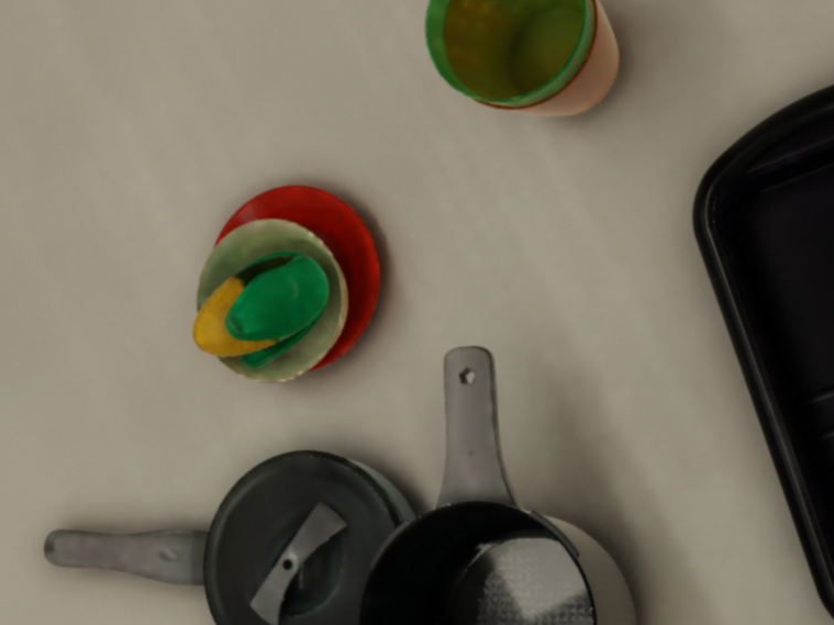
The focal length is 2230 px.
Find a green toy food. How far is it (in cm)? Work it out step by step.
Pixel: (267, 307)
Edges: (208, 352), (319, 266)
Apparent size = sqrt((319 - 208)^2 + (352 - 266)^2) = 140 px
Physical size ≈ 7.0 cm
Depth = focal length * physical size / apparent size = 2230 * 7.0 / 140 = 111.5 cm
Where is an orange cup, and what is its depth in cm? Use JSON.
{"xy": [559, 103], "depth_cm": 104.6}
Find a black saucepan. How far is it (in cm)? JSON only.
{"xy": [449, 594], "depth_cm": 109.5}
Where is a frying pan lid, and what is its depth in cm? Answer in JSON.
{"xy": [301, 570], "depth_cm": 111.1}
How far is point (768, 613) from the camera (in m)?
1.031
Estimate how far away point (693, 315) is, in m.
1.066
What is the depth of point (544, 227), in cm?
110.5
